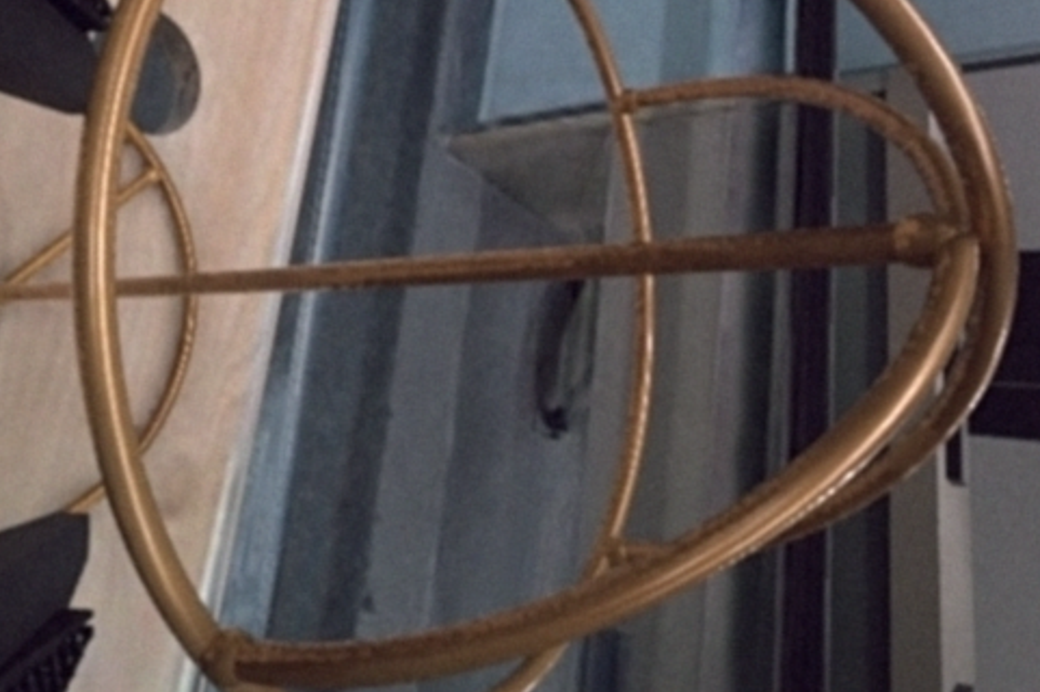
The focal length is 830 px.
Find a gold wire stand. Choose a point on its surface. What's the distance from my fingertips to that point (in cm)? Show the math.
Where the fingertips would meet: at (128, 310), depth ≈ 19.4 cm
Gold wire stand: at (965, 247), depth ≈ 10.3 cm
Forward = object depth − fingertip depth = 10.3 − 19.4 = -9.1 cm
Right of the fingertips ≈ 13.5 cm
Down from the fingertips ≈ -1.4 cm
Straight-line distance = √(forward² + right² + down²) = √((-9.1)² + 13.5² + (-1.4)²) = 16.3 cm
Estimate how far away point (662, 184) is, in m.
1.323
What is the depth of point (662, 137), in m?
1.347
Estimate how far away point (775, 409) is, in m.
1.132
